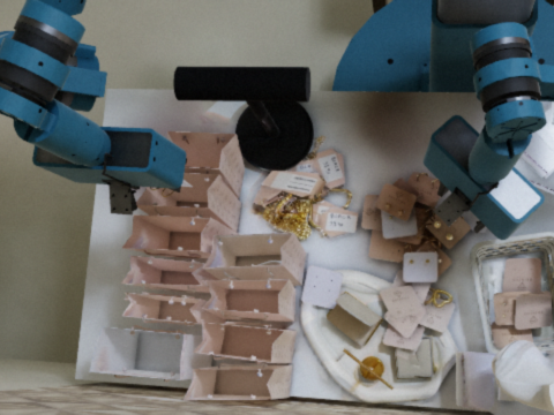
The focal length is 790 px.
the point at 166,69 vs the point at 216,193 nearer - The point at 216,193.
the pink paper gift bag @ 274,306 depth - 115.1 cm.
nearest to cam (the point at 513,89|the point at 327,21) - The point at 513,89.
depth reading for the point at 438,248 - 112.1 cm.
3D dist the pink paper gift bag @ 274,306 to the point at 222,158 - 23.9 cm.
